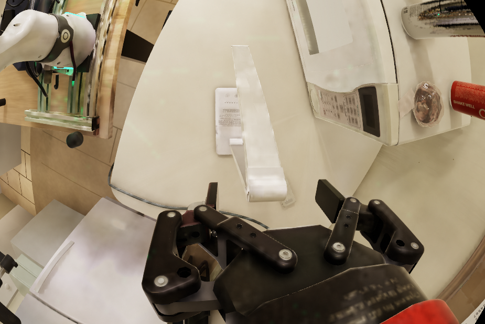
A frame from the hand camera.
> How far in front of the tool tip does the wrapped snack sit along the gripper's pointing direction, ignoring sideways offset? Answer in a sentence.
The fingertips would draw even with the wrapped snack after a forward move of 3.2 centimetres.
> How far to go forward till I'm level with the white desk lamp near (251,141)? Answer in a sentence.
Along where the gripper points, the separation between its tips and the white desk lamp is 3.7 centimetres.
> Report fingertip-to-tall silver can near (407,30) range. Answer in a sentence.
Measured at the fingertips, my distance to the tall silver can near (407,30) is 32.4 centimetres.
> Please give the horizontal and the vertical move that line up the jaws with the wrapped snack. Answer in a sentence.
Relative to where the gripper currently aims, the wrapped snack lies 27.0 centimetres right and 10.1 centimetres up.
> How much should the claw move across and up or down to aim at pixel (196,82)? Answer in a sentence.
Lining up the fingers on pixel (196,82) means moving them 11.1 centimetres left and 11.2 centimetres up.
